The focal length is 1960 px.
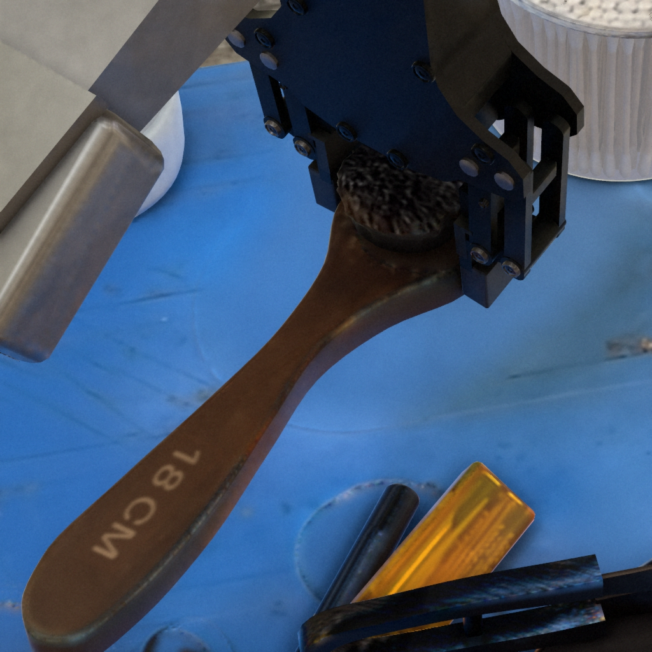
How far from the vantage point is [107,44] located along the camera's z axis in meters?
0.343

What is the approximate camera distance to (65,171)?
341mm

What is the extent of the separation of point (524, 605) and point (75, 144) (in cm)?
20.6

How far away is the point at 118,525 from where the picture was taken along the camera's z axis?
463mm

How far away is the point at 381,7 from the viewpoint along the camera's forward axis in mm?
430

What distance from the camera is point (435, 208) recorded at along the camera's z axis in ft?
1.655

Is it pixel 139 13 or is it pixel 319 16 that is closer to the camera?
pixel 139 13

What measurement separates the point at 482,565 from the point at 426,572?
0.017m

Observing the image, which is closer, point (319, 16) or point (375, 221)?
point (319, 16)

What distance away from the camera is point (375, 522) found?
54.5 centimetres

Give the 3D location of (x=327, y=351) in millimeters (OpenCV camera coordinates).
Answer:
(0, 6, 498)

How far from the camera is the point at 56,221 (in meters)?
0.341

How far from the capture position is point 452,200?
506mm

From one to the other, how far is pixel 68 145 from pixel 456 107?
5.05 inches

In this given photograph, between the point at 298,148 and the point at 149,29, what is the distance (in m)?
0.172

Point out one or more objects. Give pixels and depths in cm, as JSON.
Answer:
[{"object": "dark wooden shoe brush", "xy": [193, 476], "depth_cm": 47.1}, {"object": "black thread snipper", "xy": [629, 592], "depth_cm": 50.0}]

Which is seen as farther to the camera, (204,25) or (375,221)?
(375,221)

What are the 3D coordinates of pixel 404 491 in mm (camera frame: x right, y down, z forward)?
(22, 46, 552)
